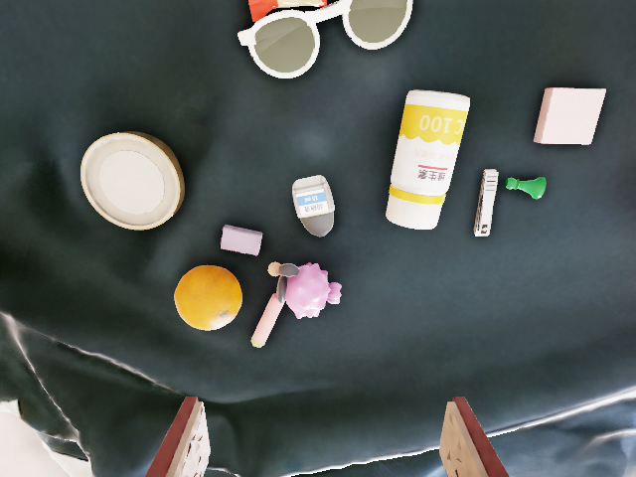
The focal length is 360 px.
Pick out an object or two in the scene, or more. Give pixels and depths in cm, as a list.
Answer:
- jar lid [114, 164]: 26.6 cm
- orange mandarin [214, 307]: 27.8 cm
- green game pawn [531, 188]: 27.7 cm
- pale pink square block [558, 124]: 26.2 cm
- white sunglasses [278, 46]: 24.3 cm
- pale pink eraser [252, 241]: 29.6 cm

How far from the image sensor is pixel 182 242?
30.0 centimetres

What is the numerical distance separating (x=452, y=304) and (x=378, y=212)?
114mm

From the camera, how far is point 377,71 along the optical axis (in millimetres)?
260

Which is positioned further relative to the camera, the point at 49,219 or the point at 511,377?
the point at 511,377

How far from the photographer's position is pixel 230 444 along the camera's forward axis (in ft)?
1.096

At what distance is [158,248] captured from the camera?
307mm

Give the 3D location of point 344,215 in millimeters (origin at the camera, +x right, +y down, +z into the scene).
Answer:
(22, -19, 298)

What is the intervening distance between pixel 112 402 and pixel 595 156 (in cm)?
46.2

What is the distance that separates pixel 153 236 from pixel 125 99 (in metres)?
0.107

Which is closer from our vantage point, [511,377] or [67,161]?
[67,161]

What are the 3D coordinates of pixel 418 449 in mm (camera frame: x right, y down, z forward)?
(89, 187, 320)

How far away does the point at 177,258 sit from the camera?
30.5cm

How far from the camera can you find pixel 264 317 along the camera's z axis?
1.047 feet

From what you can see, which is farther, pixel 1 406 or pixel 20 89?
pixel 1 406

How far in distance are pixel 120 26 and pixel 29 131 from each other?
109mm

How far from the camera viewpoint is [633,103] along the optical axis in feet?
0.878

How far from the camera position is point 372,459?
0.324 meters
